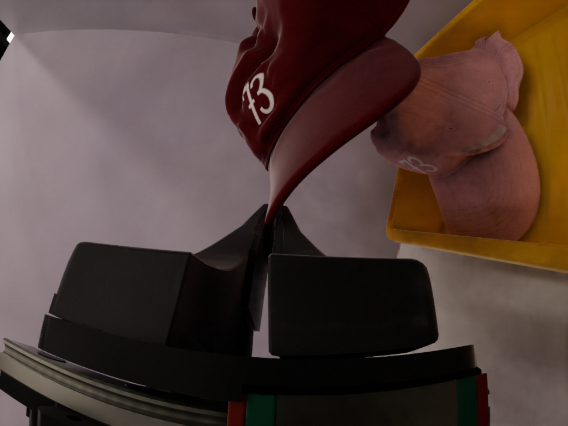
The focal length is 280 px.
Is the red hat at pixel x=340, y=47 nearer to the point the photo was taken from than the spot at x=323, y=421? Answer: no
Is the spot at x=91, y=61 located more distant from the camera compared to the spot at x=524, y=154? Answer: yes
In this picture, how far from the camera is the spot at x=118, y=294? Tell me briefly. Answer: About 3.0 centimetres from the camera.
closer to camera: the spot at x=175, y=78 or the spot at x=263, y=136? Tell me briefly. Answer: Pretty sure it's the spot at x=263, y=136.
please estimate depth for the spot at x=488, y=245
Tell me briefly. Answer: I'd say 14.8 centimetres.
